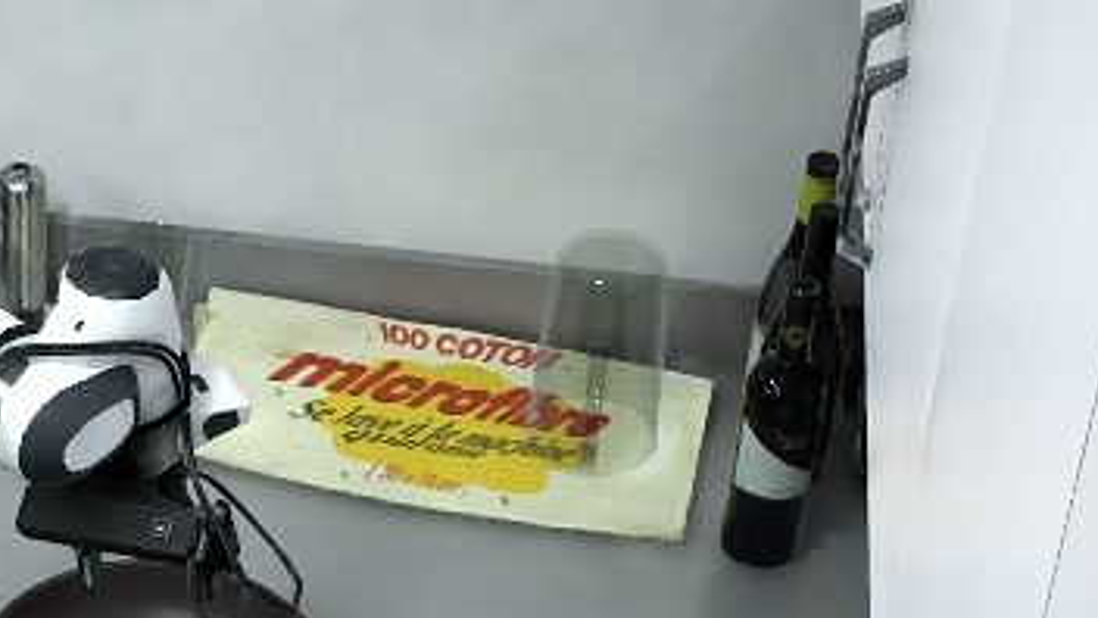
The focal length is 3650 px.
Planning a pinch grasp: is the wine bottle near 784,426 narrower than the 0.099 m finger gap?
yep
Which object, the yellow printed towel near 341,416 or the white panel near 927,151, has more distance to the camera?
the yellow printed towel
